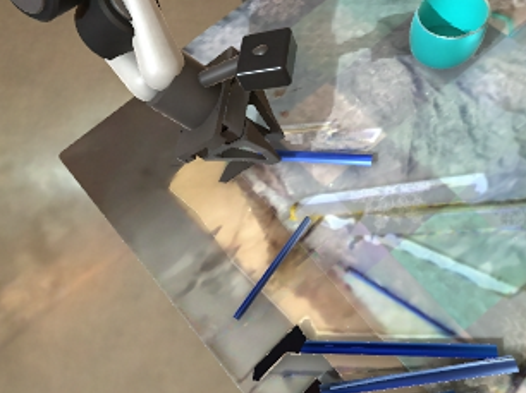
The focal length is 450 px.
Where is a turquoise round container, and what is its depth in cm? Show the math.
Position in the image: (435, 42)
Edges: (414, 15), (482, 38)
Apparent size = √((482 - 414)² + (38 - 15)²) = 72 px
Actual size ≈ 7.3 cm
Distance = focal length · actual size / apparent size = 450 · 7.3 / 72 = 45.6 cm
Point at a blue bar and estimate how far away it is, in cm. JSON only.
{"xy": [291, 338], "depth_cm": 42.5}
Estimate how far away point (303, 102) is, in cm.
52.8
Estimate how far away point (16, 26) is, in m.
1.750
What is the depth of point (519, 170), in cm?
45.2
